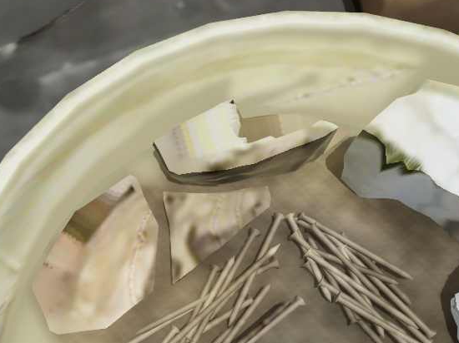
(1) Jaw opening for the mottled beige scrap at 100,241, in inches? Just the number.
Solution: 2.1
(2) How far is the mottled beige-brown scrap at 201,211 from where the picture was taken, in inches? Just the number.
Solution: 7.9
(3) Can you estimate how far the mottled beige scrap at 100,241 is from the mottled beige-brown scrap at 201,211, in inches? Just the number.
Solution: 1.6
